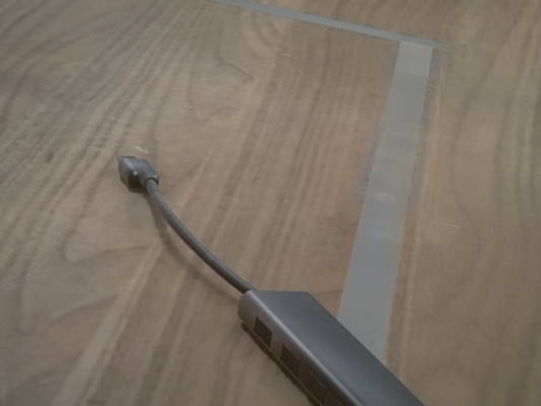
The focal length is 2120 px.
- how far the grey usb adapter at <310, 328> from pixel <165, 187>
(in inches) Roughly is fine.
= 7
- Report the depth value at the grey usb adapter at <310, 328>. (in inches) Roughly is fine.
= 27
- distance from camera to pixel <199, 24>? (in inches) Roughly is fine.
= 45
